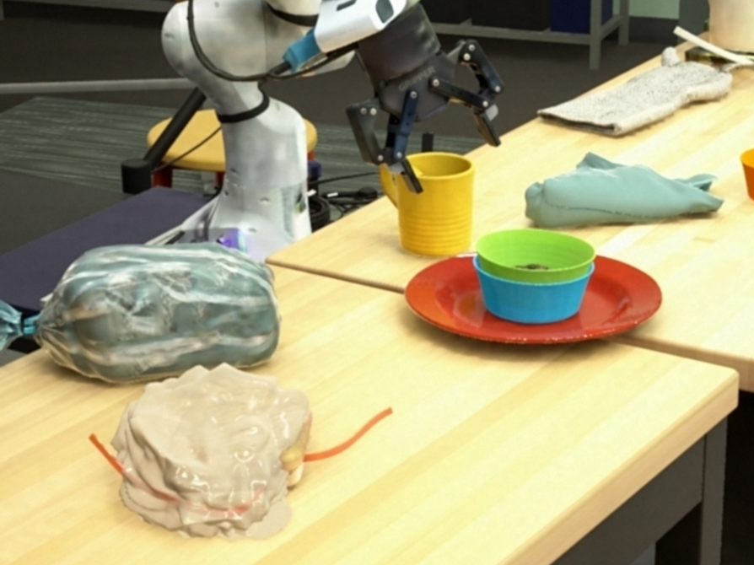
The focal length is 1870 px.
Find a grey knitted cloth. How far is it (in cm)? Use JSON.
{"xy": [695, 83], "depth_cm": 265.2}
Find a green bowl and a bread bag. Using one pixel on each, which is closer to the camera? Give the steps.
Green bowl: at (494, 255), depth ≈ 191.0 cm
Bread bag: at (177, 306), depth ≈ 172.1 cm
Compare the depths: 172.1 < 191.0
Answer: bread bag
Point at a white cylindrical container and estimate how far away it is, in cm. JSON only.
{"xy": [745, 18], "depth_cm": 288.1}
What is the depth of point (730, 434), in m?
1.85
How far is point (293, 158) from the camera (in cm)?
247.1
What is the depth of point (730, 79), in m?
2.66
